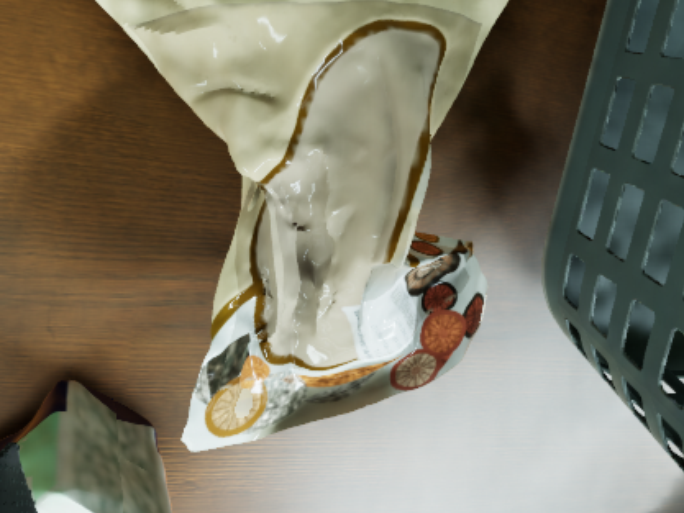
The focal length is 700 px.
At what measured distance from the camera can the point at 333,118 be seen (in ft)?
0.722

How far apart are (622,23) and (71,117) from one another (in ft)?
0.663

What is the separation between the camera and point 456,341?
0.835 feet

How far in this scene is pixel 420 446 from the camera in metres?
0.348

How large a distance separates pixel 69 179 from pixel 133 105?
0.035 metres

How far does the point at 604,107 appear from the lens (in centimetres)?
25.7

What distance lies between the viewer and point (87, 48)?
24.5cm

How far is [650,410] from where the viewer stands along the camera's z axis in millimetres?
226

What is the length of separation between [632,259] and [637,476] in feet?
0.741

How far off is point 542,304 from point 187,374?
0.169 meters

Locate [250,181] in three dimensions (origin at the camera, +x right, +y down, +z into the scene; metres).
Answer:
(-0.031, -0.025, 0.237)

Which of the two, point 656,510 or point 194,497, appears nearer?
point 194,497

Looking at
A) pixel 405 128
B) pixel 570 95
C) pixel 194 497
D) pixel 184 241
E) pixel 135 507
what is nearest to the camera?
pixel 405 128

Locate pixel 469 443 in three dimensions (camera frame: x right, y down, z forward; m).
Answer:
(0.066, 0.096, 0.356)

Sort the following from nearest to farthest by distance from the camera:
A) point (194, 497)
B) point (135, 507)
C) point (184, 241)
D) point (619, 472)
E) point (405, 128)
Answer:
point (405, 128) → point (135, 507) → point (184, 241) → point (194, 497) → point (619, 472)

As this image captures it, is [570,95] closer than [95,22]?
No

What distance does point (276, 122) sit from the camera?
214 mm

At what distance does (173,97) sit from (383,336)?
0.115 m

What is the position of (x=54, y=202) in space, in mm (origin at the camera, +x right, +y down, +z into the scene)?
(-103, -20, 260)

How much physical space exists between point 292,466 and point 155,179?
15.0cm

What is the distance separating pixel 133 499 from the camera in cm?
24.2

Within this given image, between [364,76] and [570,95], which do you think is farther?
[570,95]

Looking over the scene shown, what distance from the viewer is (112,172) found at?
26.2cm
